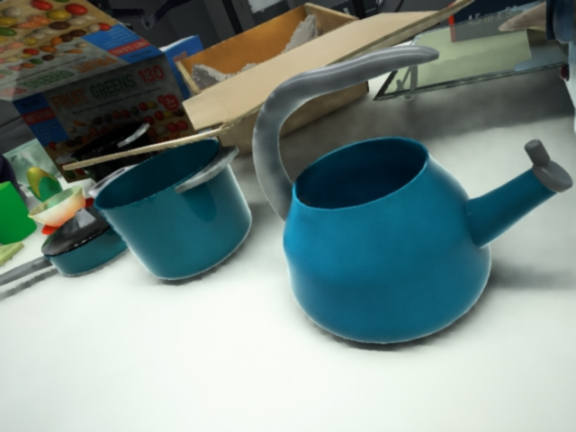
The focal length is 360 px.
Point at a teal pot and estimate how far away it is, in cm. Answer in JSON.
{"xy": [159, 218], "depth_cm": 26.1}
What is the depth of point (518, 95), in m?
0.361
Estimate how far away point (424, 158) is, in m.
0.205
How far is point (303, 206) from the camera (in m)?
0.182
